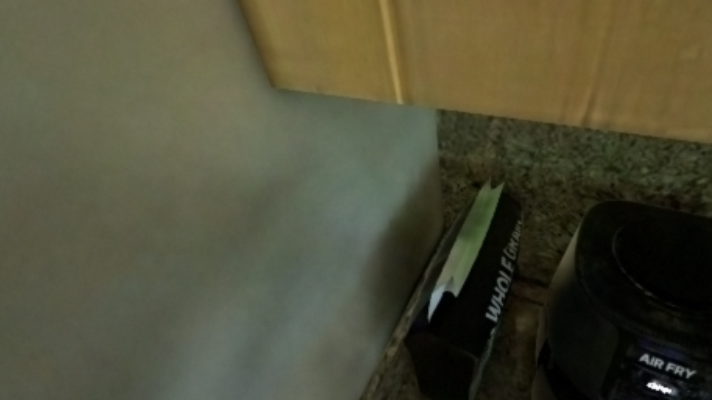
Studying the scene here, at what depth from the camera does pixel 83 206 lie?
0.745ft

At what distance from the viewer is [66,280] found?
0.759 ft

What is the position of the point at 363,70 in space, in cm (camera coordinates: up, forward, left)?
(8.9, 23.3, -1.1)

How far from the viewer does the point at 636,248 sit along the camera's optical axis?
1.162 feet

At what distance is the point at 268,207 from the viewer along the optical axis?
32.8 cm

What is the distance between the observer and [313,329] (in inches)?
16.80

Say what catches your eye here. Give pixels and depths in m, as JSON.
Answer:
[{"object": "black pouch", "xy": [479, 238], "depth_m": 0.455}, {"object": "air fryer", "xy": [647, 346], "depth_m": 0.310}]

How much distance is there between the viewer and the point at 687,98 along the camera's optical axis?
12.8 centimetres

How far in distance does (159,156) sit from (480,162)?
48.3 cm

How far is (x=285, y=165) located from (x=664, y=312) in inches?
16.48

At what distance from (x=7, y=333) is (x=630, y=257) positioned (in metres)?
0.50

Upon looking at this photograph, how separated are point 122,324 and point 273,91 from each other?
182mm

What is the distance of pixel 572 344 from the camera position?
40.0 cm

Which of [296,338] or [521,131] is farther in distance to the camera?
[521,131]

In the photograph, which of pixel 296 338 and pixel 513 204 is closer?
pixel 296 338

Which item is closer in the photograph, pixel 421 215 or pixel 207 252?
pixel 207 252

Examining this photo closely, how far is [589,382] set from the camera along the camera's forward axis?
0.39 metres

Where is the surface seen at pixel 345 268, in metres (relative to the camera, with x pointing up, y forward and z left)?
(-0.081, 0.451, 0.000)
